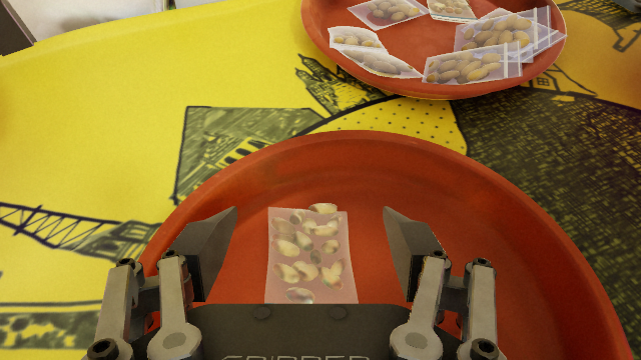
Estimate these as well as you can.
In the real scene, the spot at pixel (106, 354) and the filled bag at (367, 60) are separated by 26.0 cm, point to point.
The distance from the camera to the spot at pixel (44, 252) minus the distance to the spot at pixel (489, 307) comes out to 14.2 cm.
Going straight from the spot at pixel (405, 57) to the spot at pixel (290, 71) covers 11.1 cm.
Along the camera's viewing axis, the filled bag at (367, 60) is 28.2 cm out.
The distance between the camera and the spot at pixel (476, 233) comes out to 23.4 cm.
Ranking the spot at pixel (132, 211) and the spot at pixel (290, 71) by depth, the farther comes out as the spot at pixel (290, 71).
